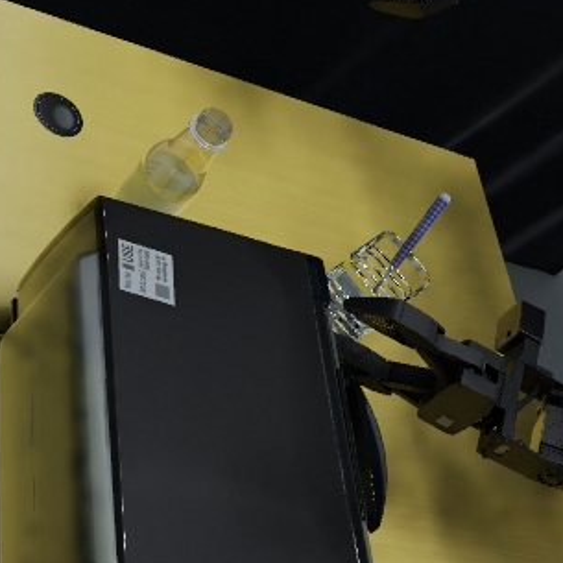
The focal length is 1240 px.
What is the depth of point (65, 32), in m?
1.42
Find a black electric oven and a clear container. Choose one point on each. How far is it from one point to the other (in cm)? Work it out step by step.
Black electric oven: at (181, 538), depth ~ 87.8 cm
Clear container: at (155, 183), depth ~ 118.7 cm
Gap in the image plane ~ 27.9 cm
Depth gap = 118.7 - 87.8 = 30.9 cm
Straight-line distance = sqrt(gap in the image plane**2 + depth gap**2) = sqrt(27.9**2 + 30.9**2) = 41.6 cm
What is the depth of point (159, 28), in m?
2.13
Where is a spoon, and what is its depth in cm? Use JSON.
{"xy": [440, 202], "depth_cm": 134.1}
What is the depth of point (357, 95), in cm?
234.3
